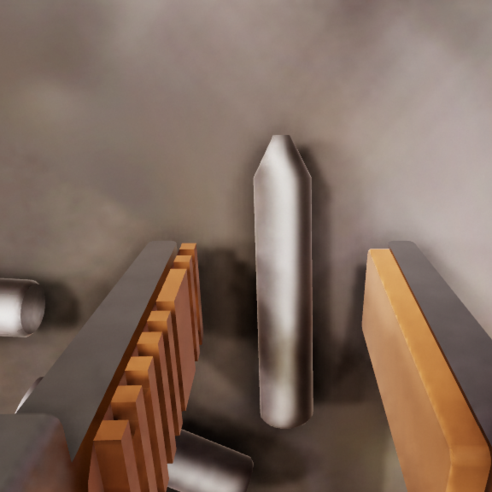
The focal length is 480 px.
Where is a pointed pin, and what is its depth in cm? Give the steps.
Position in the image: (287, 284)
Edges: (282, 135), (284, 428)
Size in the image = sqrt((284 - 282)^2 + (428 - 135)^2) = 293 px
Physical size: about 4.3 cm
Depth = focal length * physical size / size in the image = 480 * 4.3 / 293 = 7.0 cm
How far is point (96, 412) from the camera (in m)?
0.039
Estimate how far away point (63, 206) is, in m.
0.073
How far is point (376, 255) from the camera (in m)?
0.068
